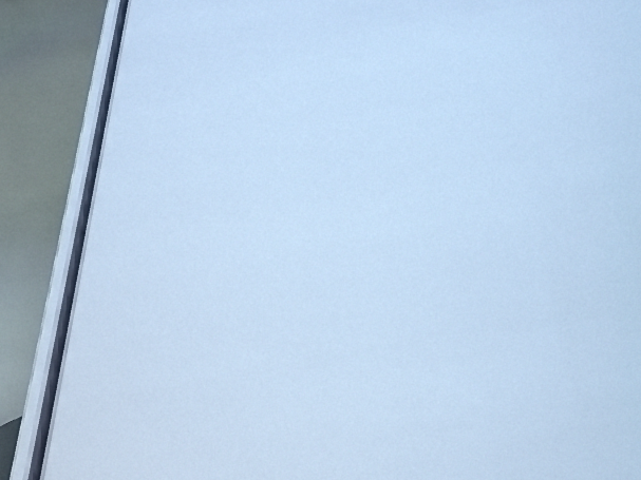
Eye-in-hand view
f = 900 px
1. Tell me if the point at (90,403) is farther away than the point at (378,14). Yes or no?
no
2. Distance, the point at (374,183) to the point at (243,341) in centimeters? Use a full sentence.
The 3D distance between the point at (374,183) and the point at (243,341) comes to 2.7cm.
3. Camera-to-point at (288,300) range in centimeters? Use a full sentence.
The point at (288,300) lies at roughly 10.1cm from the camera.
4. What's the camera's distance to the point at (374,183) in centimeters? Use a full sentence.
The distance from the camera to the point at (374,183) is 11.1cm.
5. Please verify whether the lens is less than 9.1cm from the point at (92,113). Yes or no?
no
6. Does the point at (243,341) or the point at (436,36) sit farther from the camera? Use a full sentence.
Out of the point at (243,341) and the point at (436,36), the one further from the camera is the point at (436,36).
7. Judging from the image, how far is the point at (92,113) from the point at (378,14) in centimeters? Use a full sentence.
The vector from the point at (92,113) to the point at (378,14) has a length of 4.3cm.
